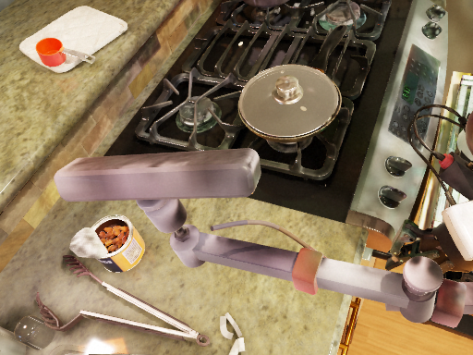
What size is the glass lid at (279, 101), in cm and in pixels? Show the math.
Physical size ≈ 19.0 cm
Edge pixels: (239, 101), (337, 101)
Apparent size = 337 - 239 = 98 px
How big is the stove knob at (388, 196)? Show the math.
Physical size ≈ 4.6 cm
Edge pixels: (378, 191), (400, 202)
Apparent size = sqrt((400 - 378)^2 + (202 - 191)^2) = 25 px
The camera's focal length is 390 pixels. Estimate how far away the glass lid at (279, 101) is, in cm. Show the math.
Depth = focal length * physical size / apparent size = 390 * 19.0 / 98 = 75.6 cm
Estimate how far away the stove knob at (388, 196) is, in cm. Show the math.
Depth = focal length * physical size / apparent size = 390 * 4.6 / 25 = 71.8 cm
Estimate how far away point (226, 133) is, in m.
0.835
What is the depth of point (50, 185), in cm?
81.6
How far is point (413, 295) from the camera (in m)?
0.312
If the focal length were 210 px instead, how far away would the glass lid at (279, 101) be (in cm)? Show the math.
Depth = focal length * physical size / apparent size = 210 * 19.0 / 98 = 40.7 cm
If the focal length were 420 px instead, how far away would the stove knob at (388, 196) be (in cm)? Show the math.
Depth = focal length * physical size / apparent size = 420 * 4.6 / 25 = 77.3 cm
